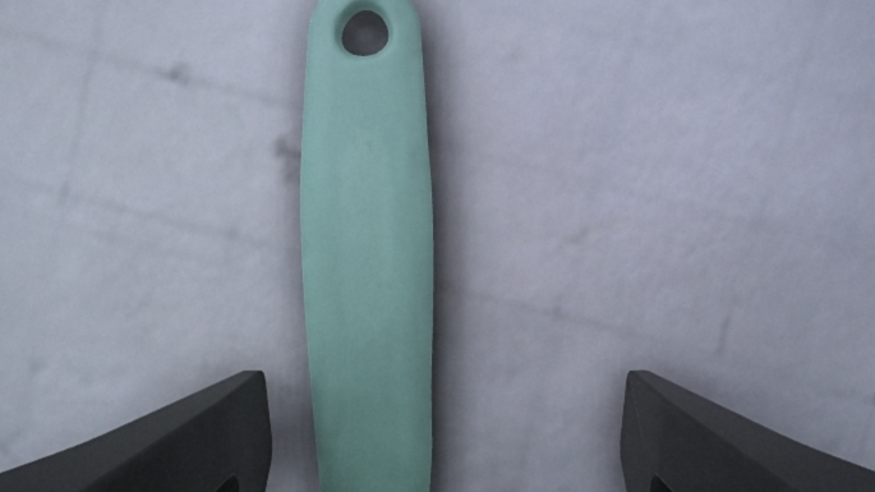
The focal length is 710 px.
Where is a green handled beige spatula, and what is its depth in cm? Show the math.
Position in the image: (383, 422)
Endpoints: (301, 230), (433, 230)
Apparent size = 433 - 301 = 132 px
True size ≈ 1.7 cm
Distance from the camera = focal length · true size / apparent size = 710 · 1.7 / 132 = 9.1 cm
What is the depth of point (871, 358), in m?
0.103
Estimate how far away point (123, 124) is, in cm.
9.9
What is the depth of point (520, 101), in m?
0.099
